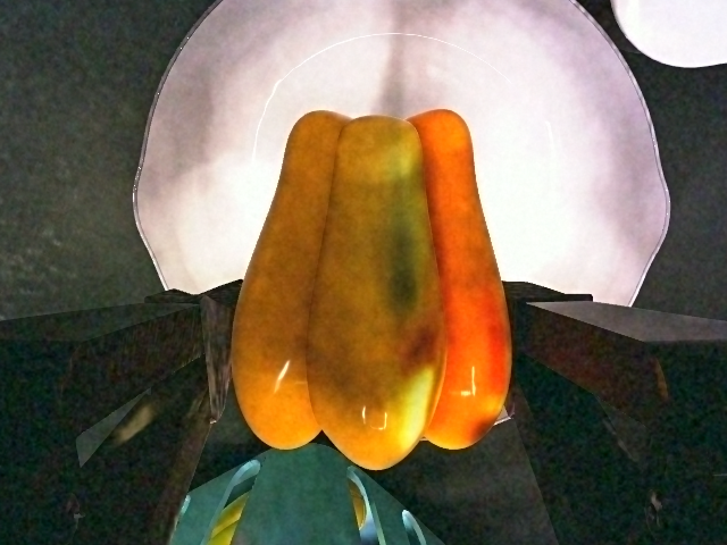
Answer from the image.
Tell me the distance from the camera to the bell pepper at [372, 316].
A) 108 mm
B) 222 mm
A) 108 mm
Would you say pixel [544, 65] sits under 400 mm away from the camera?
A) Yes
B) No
A) Yes
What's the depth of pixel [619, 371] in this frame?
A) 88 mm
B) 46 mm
A) 88 mm
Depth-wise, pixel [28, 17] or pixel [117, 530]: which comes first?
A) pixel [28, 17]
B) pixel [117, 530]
B) pixel [117, 530]
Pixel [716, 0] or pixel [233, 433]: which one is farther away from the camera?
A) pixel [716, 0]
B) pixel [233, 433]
B) pixel [233, 433]
